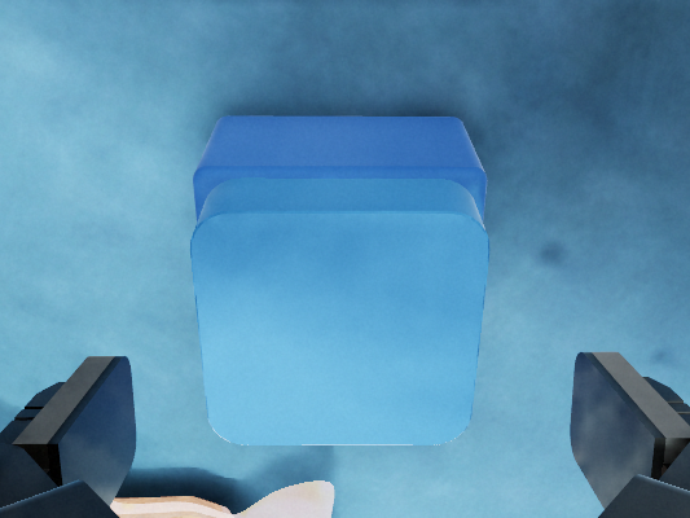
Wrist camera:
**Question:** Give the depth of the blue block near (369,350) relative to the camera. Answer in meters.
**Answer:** Around 0.166 m

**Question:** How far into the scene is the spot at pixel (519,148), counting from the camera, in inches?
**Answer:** Around 7.9 in

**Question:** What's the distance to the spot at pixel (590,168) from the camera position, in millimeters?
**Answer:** Around 204 mm

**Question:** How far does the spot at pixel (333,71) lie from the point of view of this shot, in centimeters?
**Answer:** Around 19.1 cm

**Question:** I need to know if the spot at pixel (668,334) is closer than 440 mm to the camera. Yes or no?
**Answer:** Yes

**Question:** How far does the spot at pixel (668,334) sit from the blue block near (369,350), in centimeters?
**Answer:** Around 11.3 cm

